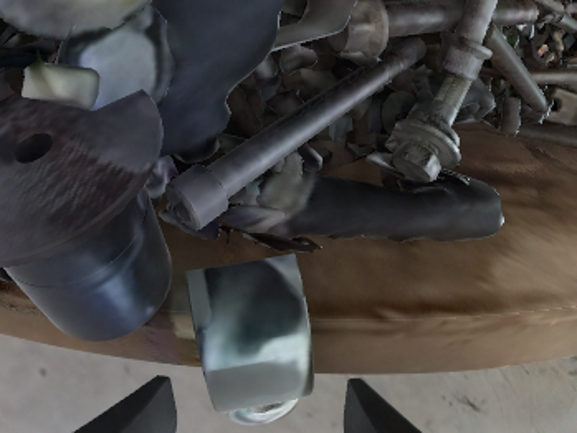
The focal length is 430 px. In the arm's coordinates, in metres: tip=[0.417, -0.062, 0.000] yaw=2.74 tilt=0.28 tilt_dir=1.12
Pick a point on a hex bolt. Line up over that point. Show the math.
Hex bolt: pixel (414, 137)
Going straight down, the gripper lands at: (260, 378)
Offset right in the picture ≈ 0.042 m
Offset up in the picture ≈ 0.036 m
Picture right, in the arm's axes = (cos(yaw), sin(yaw)) = (cos(2.74), sin(2.74)) = (-0.920, 0.391)
Picture up, in the arm's axes = (-sin(yaw), cos(yaw)) = (-0.391, -0.920)
Move = offset right × picture right + offset up × picture up = 0.042 × (-0.920, 0.391) + 0.036 × (-0.391, -0.920) = (-0.053, -0.017) m
New position = tip + move = (0.417, -0.062) + (-0.053, -0.017) = (0.364, -0.079) m
Length of the move = √((-0.053)² + (-0.017)²) = 0.056 m
Lined up before moving (within 0.02 m)? 0.056 ≥ 0.02, so no
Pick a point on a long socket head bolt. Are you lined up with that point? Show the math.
Long socket head bolt: pixel (280, 139)
Going straight down, the gripper lands at: (260, 378)
Offset right in the picture ≈ 0.003 m
Offset up in the picture ≈ 0.046 m
Picture right, in the arm's axes = (cos(yaw), sin(yaw)) = (cos(2.74), sin(2.74)) = (-0.920, 0.391)
Picture up, in the arm's axes = (-sin(yaw), cos(yaw)) = (-0.391, -0.920)
Move = offset right × picture right + offset up × picture up = 0.003 × (-0.920, 0.391) + 0.046 × (-0.391, -0.920) = (-0.021, -0.041) m
New position = tip + move = (0.417, -0.062) + (-0.021, -0.041) = (0.396, -0.103) m
Length of the move = √((-0.021)² + (-0.041)²) = 0.046 m
Lined up (within 0.02 m)? 0.046 ≥ 0.02, so no
